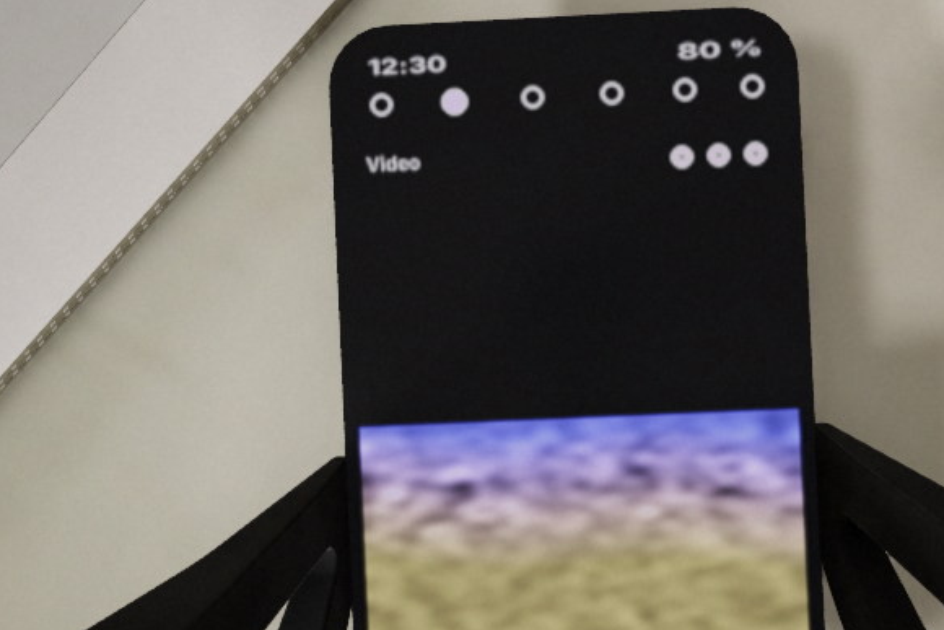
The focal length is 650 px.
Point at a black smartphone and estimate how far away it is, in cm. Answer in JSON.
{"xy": [549, 240], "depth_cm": 10.7}
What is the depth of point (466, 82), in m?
0.108
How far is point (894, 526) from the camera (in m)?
0.083
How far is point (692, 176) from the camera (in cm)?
10.7
